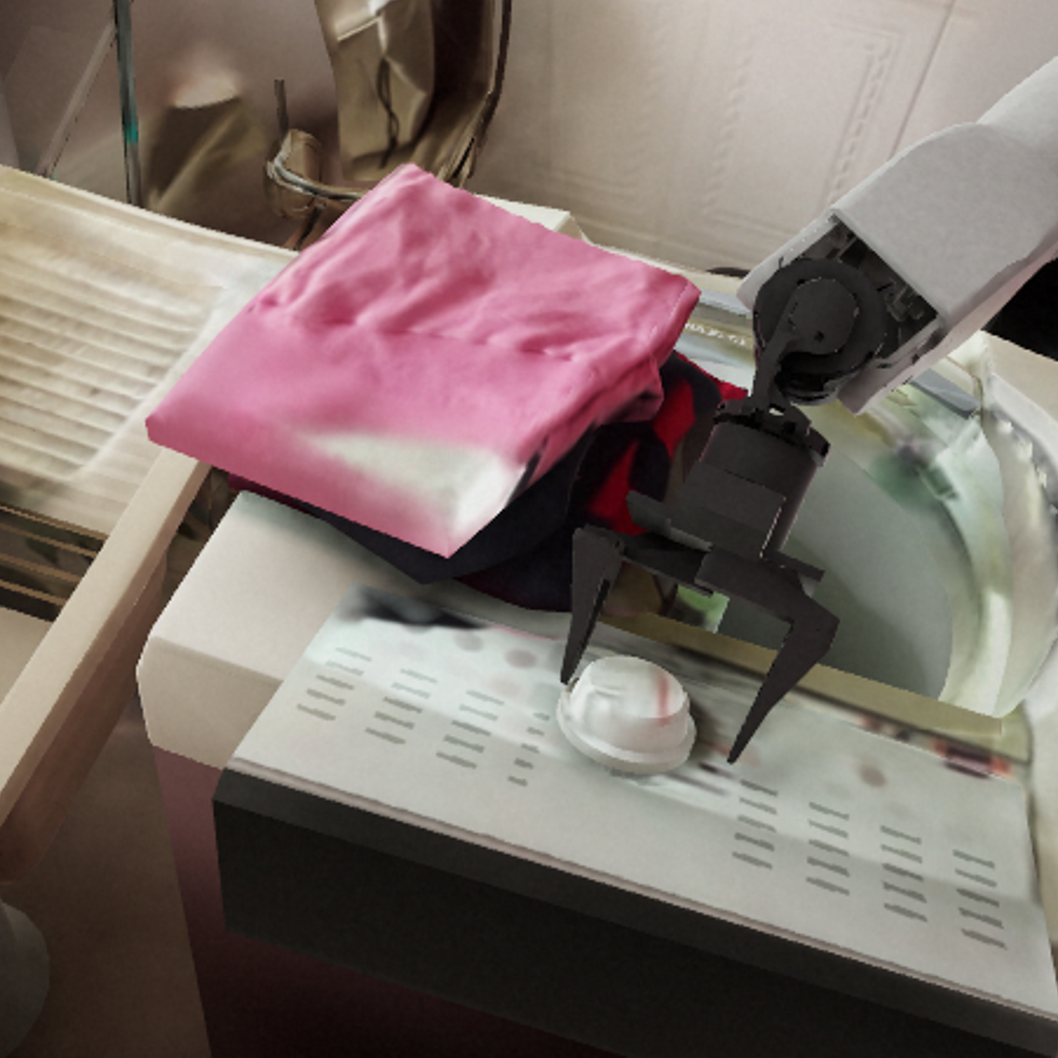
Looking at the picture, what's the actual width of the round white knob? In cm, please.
6.9
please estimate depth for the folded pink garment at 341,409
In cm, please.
62.7
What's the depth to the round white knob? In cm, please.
59.2
